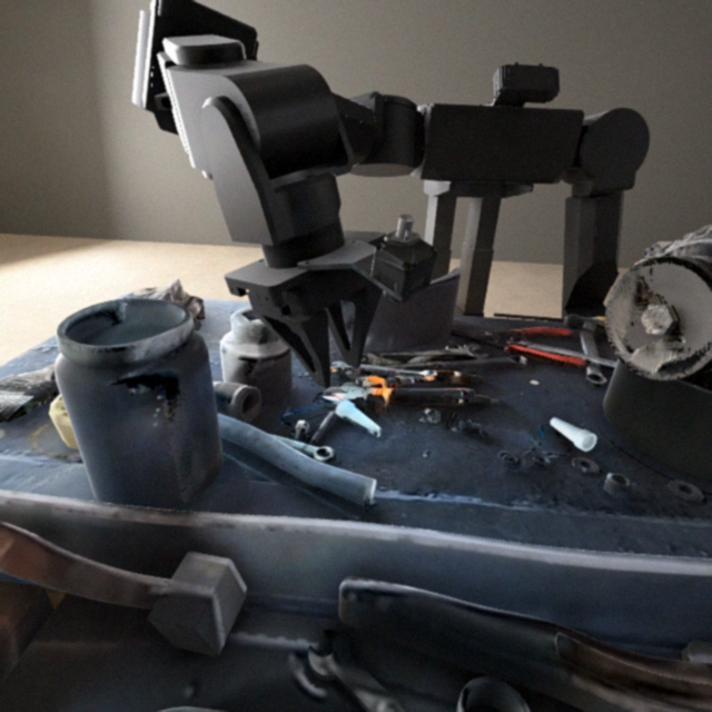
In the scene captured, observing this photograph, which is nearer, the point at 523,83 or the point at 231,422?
the point at 231,422

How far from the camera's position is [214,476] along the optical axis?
294 millimetres

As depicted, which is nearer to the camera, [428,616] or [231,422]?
[428,616]

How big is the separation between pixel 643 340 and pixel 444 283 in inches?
8.98

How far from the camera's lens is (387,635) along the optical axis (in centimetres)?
19.7

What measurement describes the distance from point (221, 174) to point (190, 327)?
0.093m

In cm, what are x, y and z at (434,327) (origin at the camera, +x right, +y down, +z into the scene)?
(9.4, -3.4, 52.5)

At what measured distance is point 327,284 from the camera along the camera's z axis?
281 millimetres

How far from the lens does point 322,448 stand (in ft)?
1.103

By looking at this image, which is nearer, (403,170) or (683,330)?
(683,330)

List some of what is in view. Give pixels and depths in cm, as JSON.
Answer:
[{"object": "pale blue nozzle", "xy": [373, 428], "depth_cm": 35.7}, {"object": "open jar", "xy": [134, 414], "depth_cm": 23.6}, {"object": "orange handled pliers", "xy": [367, 397], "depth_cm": 38.7}, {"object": "washer", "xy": [694, 497], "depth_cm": 30.5}, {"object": "hammer", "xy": [199, 621], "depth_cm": 18.6}]

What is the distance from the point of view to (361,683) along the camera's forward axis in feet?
0.636

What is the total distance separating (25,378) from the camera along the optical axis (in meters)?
0.397

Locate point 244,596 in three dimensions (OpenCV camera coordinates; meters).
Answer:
(-0.057, 0.123, 0.222)

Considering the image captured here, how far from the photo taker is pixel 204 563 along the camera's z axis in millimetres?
205

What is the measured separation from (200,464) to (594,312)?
2.887ft

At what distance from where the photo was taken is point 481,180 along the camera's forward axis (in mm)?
754

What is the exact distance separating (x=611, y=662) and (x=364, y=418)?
0.730ft
